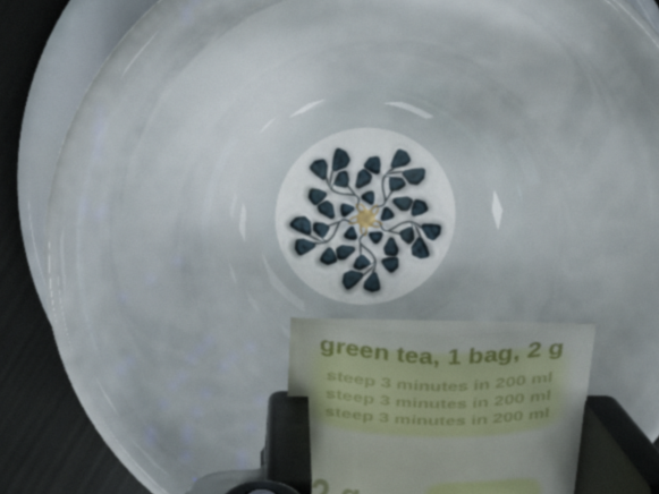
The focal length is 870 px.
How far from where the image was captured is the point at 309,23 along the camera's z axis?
0.664 ft

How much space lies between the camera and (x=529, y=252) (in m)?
0.24

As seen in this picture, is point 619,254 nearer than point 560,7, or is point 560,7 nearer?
point 560,7

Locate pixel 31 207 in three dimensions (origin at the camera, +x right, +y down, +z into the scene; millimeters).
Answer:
(-80, -10, 234)

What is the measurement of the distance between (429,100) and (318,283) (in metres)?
0.06

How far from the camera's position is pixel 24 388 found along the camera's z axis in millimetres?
260

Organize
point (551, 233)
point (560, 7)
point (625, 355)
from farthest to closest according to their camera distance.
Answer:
1. point (551, 233)
2. point (625, 355)
3. point (560, 7)

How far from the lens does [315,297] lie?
248 millimetres

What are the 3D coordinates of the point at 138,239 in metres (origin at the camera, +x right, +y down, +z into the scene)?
(-0.045, -0.002, 0.206)

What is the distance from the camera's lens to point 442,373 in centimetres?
15.6

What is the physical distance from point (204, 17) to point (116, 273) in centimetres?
6.1

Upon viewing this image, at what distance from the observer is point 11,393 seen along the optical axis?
10.23 inches

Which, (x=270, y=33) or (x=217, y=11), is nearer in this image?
(x=217, y=11)

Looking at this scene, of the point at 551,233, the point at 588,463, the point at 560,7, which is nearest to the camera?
the point at 588,463

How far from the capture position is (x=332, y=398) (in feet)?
0.51

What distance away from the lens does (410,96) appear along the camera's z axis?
0.768 feet

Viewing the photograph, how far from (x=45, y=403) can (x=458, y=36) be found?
16.0 centimetres

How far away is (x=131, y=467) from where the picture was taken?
0.19 metres

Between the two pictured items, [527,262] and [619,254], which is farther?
[527,262]

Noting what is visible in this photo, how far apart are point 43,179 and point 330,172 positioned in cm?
7.7

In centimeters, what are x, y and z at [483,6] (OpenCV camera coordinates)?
(3.3, -5.2, 19.0)

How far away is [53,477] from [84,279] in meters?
0.11

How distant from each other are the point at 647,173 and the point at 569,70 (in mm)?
29
